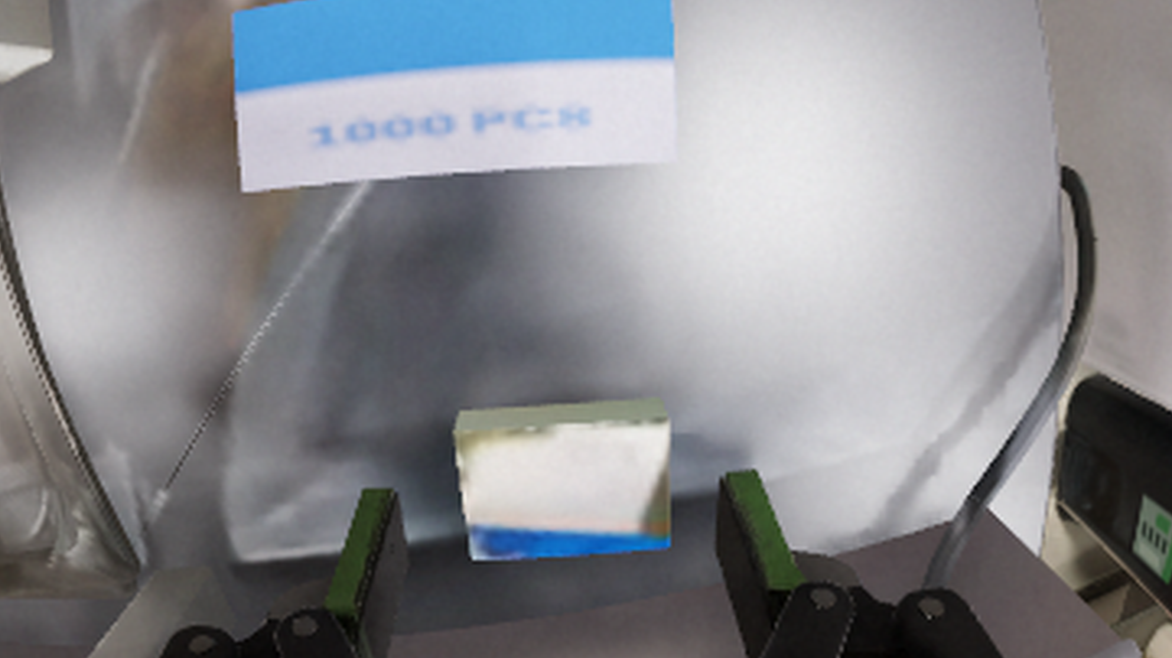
Looking at the small white block, how wide is it?
=> 48 mm
